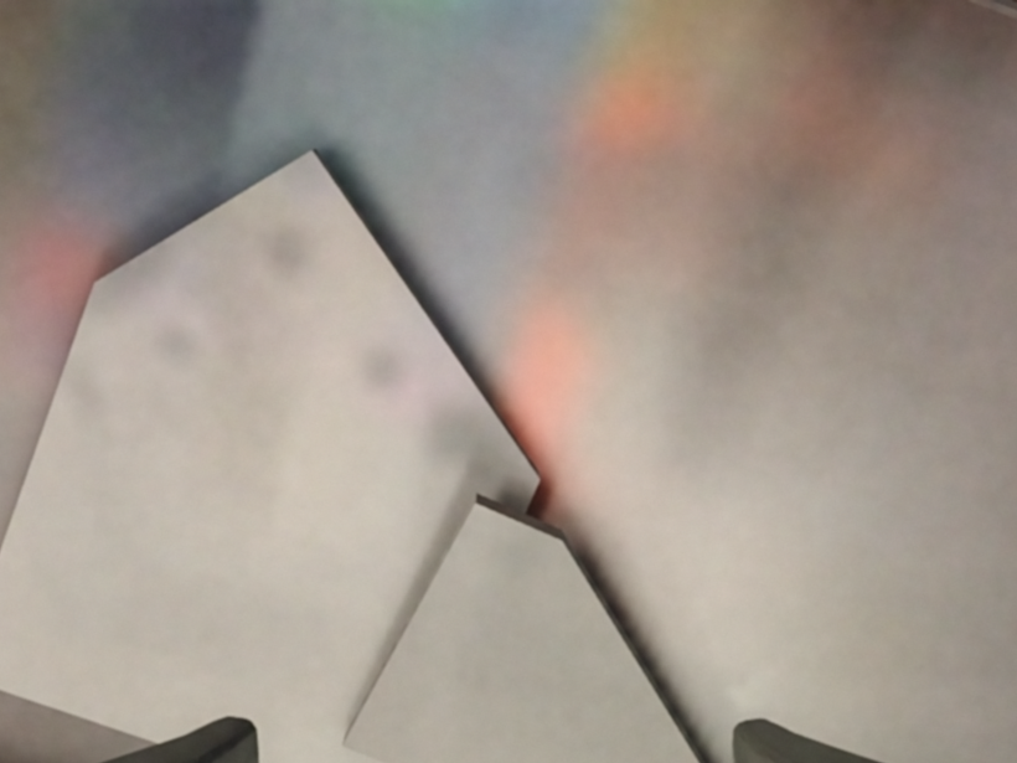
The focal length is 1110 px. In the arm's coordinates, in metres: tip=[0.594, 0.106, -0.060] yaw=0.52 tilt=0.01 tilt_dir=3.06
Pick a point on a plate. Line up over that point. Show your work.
Plate: pixel (535, 661)
Going straight down, the gripper lands at: (497, 608)
Error right in the image ≈ 0.005 m
Error up in the image ≈ -0.009 m
Image right, in the arm's axes = (cos(yaw), sin(yaw)) = (cos(0.52), sin(0.52)) = (0.868, 0.497)
Image up, in the arm's axes = (-sin(yaw), cos(yaw)) = (-0.497, 0.868)
Move = error right × image right + error up × image up = 0.005 × (0.868, 0.497) + (-0.009) × (-0.497, 0.868) = (0.009, -0.005) m
Goal = tip + move = (0.594, 0.106) + (0.009, -0.005) = (0.603, 0.101) m
Length of the move = √(0.009² + (-0.005)²) = 0.010 m
Lined up to begin with (within 0.02 m)? 0.010 < 0.02, so yes
